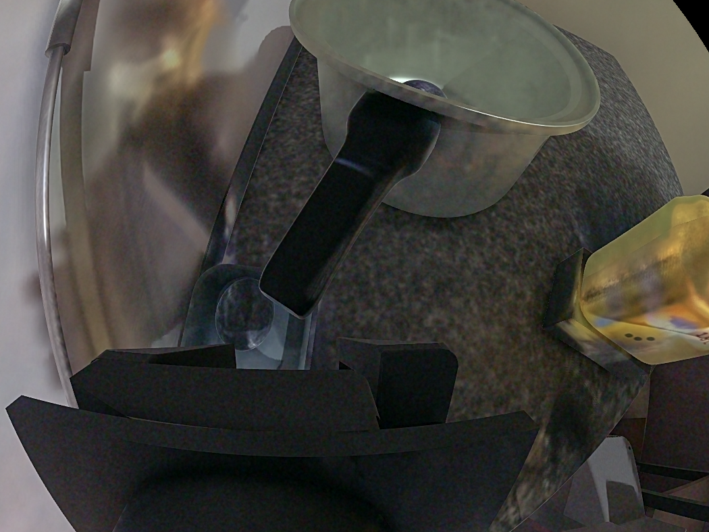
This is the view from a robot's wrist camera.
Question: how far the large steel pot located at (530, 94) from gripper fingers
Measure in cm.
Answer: 33.5

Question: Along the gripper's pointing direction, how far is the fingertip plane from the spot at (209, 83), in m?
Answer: 0.113

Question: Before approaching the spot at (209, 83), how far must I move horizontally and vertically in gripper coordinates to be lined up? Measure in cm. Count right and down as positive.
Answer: [-6.8, -17.4]

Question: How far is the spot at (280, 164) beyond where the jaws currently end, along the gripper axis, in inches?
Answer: 8.2

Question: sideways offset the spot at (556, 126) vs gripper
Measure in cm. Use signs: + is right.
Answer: 15.2

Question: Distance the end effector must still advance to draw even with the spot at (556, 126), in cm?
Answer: 1.0

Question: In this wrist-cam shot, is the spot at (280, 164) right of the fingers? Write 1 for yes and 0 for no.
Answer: 0

